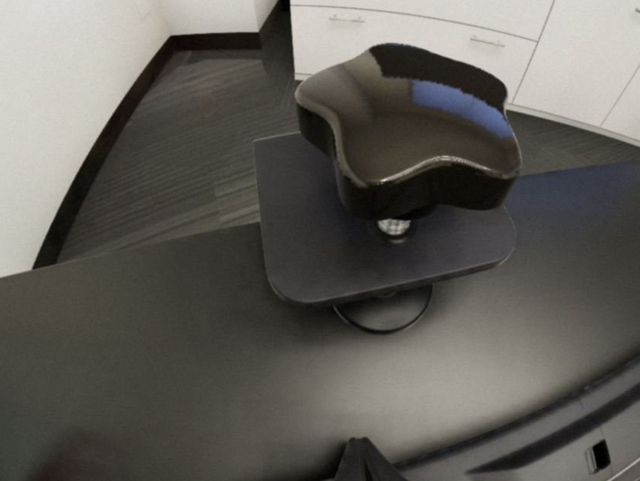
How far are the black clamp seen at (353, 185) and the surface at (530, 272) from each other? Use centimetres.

12.3

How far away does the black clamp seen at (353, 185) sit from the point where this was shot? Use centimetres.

6.0

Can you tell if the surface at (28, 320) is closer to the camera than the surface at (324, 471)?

No.

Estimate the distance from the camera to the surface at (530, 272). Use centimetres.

14.4

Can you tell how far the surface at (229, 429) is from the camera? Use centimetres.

12.1

